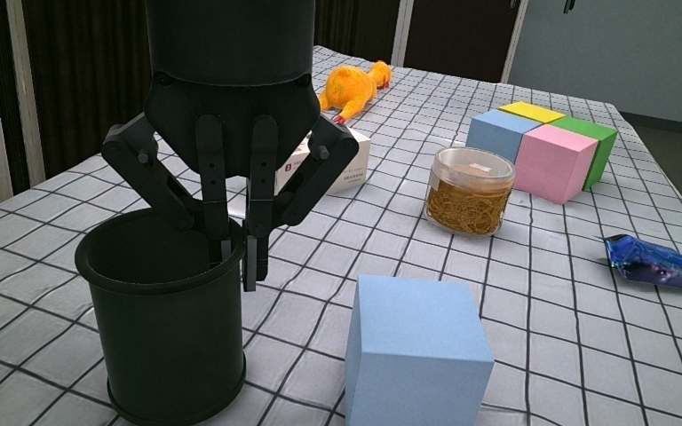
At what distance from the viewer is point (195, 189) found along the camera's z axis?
0.565m

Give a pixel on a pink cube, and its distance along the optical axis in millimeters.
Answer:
(545, 147), 627 millimeters

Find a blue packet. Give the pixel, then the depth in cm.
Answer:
[662, 269], 47.9 cm

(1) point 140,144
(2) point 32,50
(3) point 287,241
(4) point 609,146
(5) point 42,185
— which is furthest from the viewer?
(2) point 32,50

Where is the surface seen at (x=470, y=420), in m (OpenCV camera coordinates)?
(0.072, 0.115, 0.294)

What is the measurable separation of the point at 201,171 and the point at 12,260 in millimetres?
260

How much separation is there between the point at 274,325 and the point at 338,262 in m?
0.102

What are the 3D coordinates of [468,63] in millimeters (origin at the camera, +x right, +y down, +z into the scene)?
(425, -499, 1761)

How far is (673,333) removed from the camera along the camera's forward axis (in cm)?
43.2

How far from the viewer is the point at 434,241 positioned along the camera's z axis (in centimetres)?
52.3

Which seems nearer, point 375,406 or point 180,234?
point 375,406

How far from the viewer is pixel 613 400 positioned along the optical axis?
1.177 ft

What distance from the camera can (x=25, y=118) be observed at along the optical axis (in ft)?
3.541

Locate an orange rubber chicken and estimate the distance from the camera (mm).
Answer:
(348, 79), 849 mm

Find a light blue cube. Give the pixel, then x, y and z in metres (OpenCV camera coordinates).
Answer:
(414,367), at (0.038, 0.081, 0.275)

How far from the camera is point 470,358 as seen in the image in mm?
273

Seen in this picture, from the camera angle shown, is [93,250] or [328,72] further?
[328,72]

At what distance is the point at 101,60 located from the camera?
3.598 feet

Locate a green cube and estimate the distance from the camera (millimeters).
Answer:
(582, 128), 687 millimeters

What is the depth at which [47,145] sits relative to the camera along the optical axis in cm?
114.9

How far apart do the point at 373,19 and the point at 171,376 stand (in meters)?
1.338

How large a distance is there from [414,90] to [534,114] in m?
0.372
